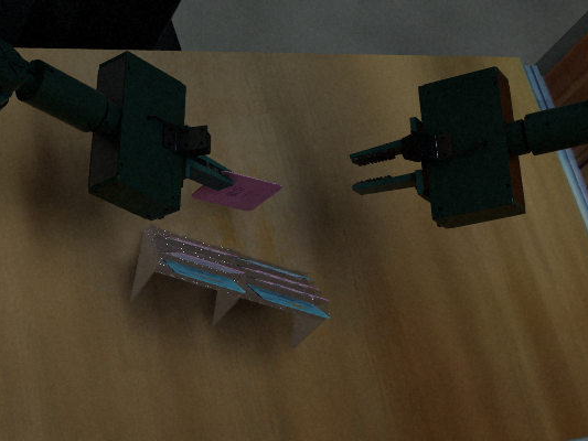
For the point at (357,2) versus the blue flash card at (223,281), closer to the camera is the blue flash card at (223,281).
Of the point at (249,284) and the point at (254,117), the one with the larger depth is the point at (254,117).
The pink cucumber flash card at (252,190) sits 4.4 feet from the camera.
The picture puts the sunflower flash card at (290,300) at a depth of 4.2 feet.
